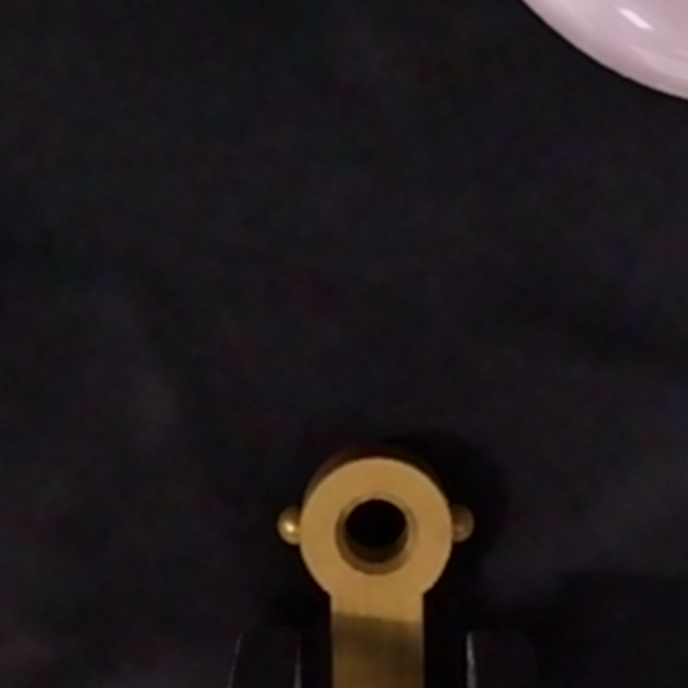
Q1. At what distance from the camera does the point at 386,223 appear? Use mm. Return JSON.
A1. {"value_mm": 180}

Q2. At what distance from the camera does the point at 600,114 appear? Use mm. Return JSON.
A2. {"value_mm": 178}

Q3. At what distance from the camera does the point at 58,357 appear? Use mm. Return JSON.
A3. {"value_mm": 184}

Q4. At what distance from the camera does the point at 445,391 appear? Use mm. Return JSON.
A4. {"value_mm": 184}

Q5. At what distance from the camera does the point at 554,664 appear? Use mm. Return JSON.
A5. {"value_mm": 190}

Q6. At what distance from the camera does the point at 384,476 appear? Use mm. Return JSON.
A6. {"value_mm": 175}

